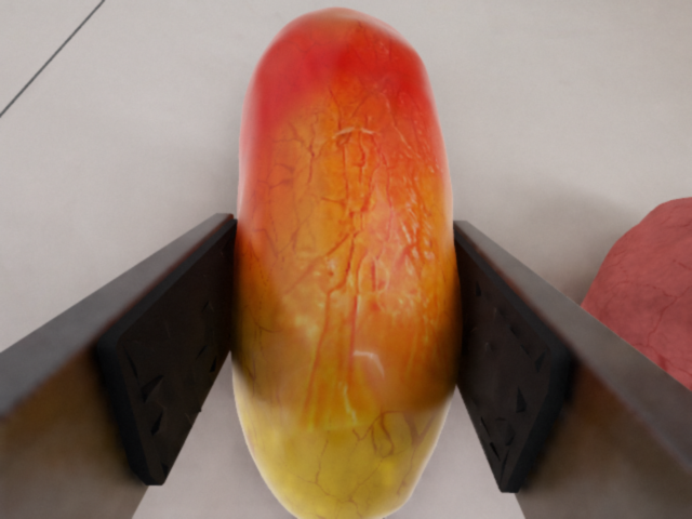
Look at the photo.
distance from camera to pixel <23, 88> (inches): 4.7
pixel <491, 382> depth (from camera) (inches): 1.8
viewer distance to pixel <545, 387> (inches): 1.4
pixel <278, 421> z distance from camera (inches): 1.9
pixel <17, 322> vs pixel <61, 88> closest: pixel <17, 322>
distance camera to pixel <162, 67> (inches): 4.8
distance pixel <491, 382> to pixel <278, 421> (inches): 1.2
